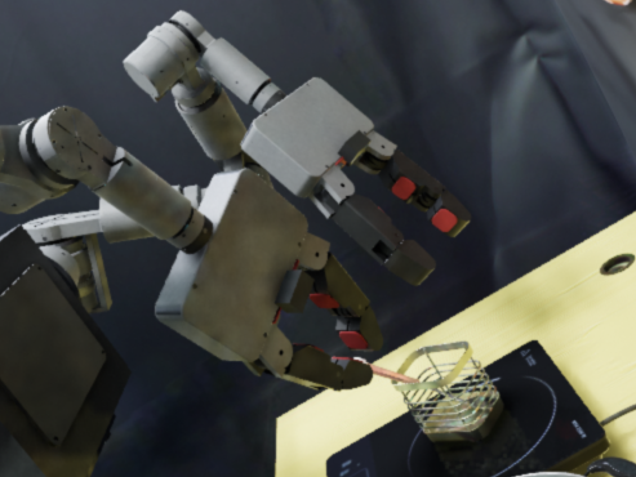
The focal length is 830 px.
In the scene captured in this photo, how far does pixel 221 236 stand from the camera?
83.6 cm

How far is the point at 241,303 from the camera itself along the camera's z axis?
851 millimetres

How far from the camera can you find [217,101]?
47.15 inches

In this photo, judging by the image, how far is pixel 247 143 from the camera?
108.7 centimetres

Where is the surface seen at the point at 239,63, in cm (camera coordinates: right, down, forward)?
(-10.6, -23.5, 112.8)

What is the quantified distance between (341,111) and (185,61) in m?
0.222

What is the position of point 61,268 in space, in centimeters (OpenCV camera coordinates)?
(-33.9, 4.0, 111.9)

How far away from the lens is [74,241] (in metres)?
1.311

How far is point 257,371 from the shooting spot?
0.907 m

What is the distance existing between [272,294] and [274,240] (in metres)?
0.058

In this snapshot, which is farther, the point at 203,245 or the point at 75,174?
the point at 203,245

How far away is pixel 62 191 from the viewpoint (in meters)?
0.758

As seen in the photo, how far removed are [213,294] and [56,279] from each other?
1.099 feet

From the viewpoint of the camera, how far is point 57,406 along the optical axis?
2.926ft

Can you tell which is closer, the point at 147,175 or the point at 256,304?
the point at 147,175

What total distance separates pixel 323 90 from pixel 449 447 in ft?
1.688

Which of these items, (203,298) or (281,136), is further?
(281,136)

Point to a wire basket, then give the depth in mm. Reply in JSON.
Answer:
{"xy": [445, 424], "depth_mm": 1056}
